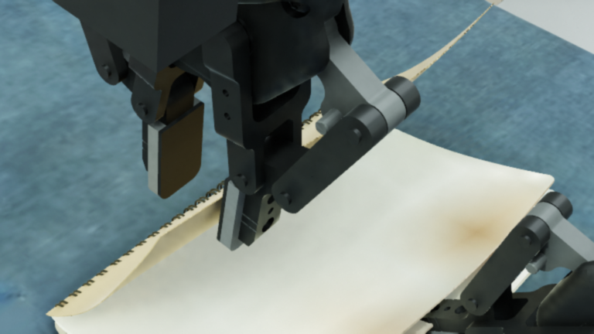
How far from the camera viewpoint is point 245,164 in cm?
32.6

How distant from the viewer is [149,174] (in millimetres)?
372

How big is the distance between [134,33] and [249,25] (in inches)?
3.35

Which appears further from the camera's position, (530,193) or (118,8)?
(530,193)

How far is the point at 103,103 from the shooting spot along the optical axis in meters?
0.578

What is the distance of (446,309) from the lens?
1.410 ft

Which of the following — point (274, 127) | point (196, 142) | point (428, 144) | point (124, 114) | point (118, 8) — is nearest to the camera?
point (118, 8)

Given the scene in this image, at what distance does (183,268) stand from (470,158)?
0.518 feet

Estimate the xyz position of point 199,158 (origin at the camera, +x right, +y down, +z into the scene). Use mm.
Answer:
(-37, -3, 384)

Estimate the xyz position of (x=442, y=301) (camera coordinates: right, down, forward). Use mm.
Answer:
(63, 58, 436)

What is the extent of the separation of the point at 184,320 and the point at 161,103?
0.135m

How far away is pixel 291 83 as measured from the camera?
0.965ft

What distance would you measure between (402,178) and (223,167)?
0.099m

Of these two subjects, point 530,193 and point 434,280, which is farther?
point 530,193

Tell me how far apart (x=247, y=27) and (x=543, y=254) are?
0.149m

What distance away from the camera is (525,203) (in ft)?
1.558

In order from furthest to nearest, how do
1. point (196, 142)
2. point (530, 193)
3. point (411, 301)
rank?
point (530, 193)
point (411, 301)
point (196, 142)

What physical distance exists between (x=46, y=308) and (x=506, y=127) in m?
0.277

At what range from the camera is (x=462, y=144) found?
56.6cm

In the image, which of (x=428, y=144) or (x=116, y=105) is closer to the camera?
(x=428, y=144)

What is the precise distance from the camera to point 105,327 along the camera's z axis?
1.458 feet

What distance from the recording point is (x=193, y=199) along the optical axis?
52.4 cm

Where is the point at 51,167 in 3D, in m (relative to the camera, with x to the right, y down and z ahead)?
(-0.131, 0.000, 0.537)
